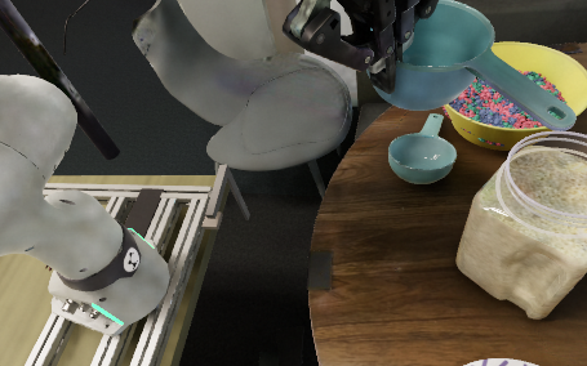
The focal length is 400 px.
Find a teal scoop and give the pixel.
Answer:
[436, 79]

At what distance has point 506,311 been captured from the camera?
397 millimetres

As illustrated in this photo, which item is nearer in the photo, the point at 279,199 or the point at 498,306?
the point at 498,306

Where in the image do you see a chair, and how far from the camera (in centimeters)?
(243, 96), 173.3 centimeters

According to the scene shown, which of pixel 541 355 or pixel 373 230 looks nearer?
pixel 541 355

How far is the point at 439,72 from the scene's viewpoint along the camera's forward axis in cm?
27.1

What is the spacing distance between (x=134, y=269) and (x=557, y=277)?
0.564 metres

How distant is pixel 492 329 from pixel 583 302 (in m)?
0.094

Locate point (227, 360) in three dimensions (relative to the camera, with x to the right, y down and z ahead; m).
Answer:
(-0.250, 0.672, 1.473)

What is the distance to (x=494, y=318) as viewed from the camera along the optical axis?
0.394 m

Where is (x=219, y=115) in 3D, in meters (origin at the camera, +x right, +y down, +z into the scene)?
(-0.308, -0.281, 1.670)

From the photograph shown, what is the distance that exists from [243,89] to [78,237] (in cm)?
132.7

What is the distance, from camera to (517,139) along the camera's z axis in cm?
48.3

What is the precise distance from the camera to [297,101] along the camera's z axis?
66.17 inches

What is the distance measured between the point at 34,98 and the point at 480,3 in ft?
4.524

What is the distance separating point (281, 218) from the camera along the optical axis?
1.857 m

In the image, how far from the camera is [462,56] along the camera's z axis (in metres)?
0.328

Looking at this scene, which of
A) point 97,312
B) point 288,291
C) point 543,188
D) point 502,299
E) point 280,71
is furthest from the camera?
point 280,71

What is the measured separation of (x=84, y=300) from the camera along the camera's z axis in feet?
2.017
